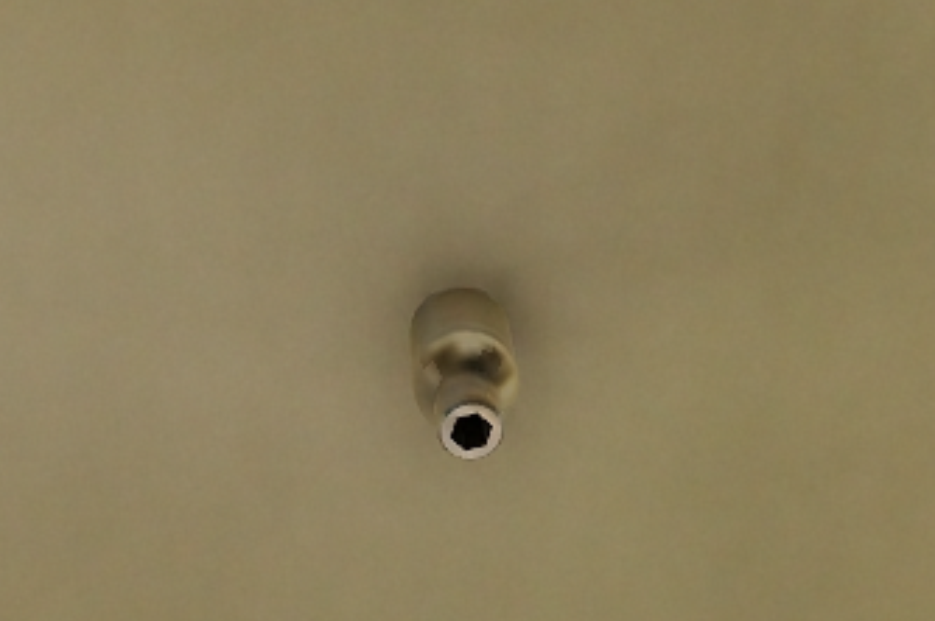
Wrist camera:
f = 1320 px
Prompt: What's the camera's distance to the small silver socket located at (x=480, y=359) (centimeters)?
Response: ~14.0 centimeters.

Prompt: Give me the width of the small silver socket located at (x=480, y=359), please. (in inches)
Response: ~0.4 inches.

